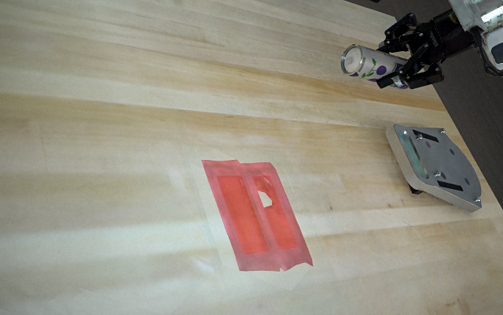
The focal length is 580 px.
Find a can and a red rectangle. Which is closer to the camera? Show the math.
Can: at (361, 61), depth ≈ 94.3 cm
Red rectangle: at (247, 240), depth ≈ 72.5 cm
Depths: 72.5 < 94.3
Answer: red rectangle
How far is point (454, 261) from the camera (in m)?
1.005
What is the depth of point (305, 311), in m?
0.724
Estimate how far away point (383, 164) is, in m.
1.036
